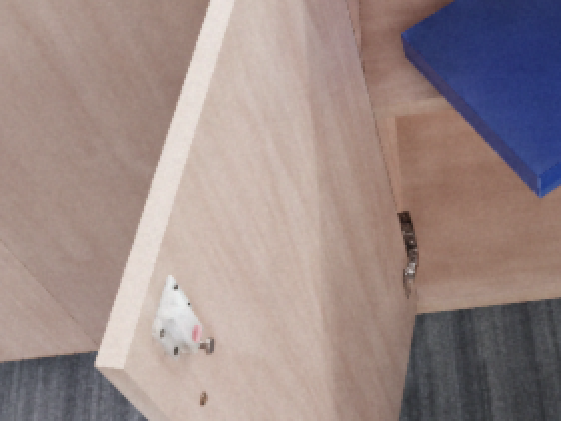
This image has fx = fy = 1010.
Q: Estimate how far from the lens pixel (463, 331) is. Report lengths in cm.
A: Approx. 142.3 cm
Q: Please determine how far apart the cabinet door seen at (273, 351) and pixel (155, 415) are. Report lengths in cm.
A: Approx. 19.5 cm
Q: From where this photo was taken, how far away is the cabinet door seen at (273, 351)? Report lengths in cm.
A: Approx. 77.1 cm
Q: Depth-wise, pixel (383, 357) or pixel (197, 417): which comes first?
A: Pixel (197, 417)
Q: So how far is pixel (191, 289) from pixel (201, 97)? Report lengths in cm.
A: Approx. 11.5 cm
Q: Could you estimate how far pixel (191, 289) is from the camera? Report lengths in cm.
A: Approx. 60.6 cm
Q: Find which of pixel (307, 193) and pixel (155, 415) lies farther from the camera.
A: Pixel (307, 193)
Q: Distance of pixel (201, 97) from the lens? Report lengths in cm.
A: Approx. 60.9 cm
